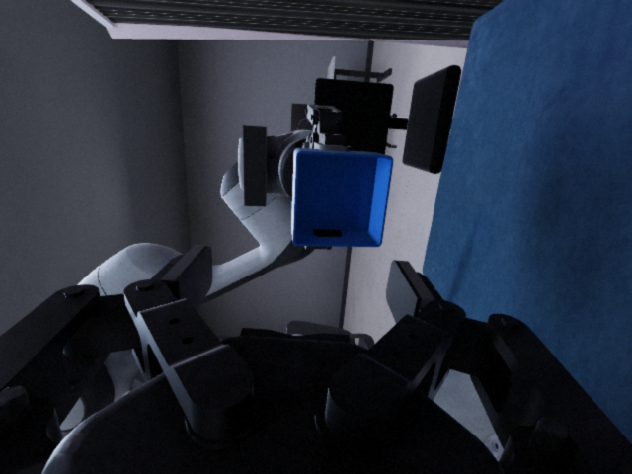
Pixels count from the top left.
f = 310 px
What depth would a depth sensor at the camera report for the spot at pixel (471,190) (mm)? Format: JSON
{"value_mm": 633}
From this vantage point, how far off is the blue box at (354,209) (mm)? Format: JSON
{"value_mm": 246}
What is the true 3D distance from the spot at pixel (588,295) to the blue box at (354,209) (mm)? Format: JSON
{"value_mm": 337}
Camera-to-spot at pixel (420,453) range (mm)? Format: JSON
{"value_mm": 57}
